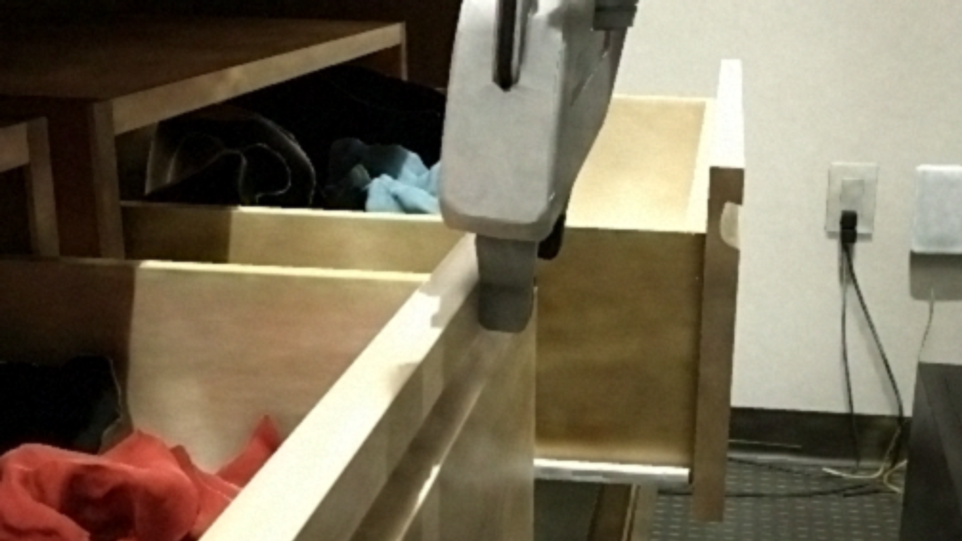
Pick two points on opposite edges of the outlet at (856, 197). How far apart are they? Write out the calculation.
Actual size ≈ 7.4 cm
Endpoints: (828, 196), (875, 199)
Apparent size = sqrt((875 - 828)^2 + (199 - 196)^2) = 47 px
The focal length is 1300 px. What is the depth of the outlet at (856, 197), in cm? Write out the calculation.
Depth = focal length * actual size / apparent size = 1300 * 7.4 / 47 = 204.7 cm
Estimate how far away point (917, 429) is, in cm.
122.3
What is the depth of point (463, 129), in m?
0.391
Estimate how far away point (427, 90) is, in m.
1.248
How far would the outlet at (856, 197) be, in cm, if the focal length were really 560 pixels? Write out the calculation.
Depth = focal length * actual size / apparent size = 560 * 7.4 / 47 = 88.2 cm
